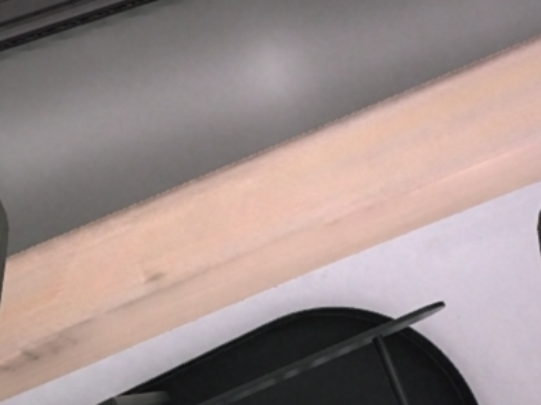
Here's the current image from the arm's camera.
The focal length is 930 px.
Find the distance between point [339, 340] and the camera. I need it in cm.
50.4 cm.
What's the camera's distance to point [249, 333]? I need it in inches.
18.8 in.
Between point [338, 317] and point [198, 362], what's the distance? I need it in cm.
8.0 cm.
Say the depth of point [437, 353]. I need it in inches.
18.9 in.
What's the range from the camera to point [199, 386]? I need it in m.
0.500 m.
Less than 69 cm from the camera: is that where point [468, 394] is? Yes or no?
Yes.
